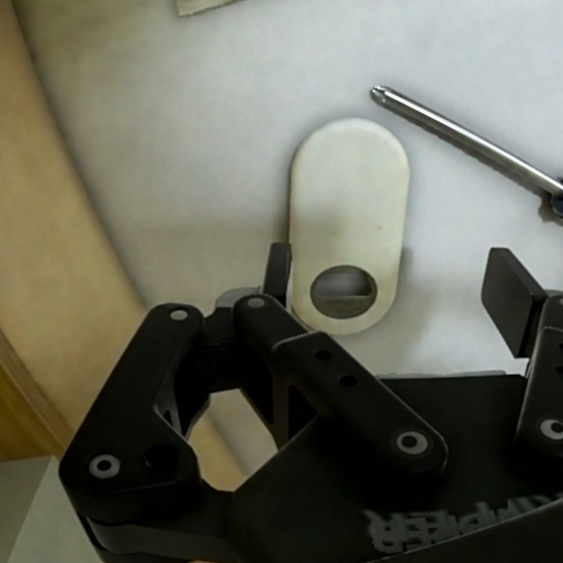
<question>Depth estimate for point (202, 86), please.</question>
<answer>19.3 centimetres</answer>
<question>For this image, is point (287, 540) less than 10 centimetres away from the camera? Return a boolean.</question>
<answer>true</answer>
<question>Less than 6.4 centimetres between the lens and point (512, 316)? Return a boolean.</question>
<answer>false</answer>
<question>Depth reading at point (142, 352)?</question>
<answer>10.1 centimetres</answer>
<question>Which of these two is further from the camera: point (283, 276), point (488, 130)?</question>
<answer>point (488, 130)</answer>
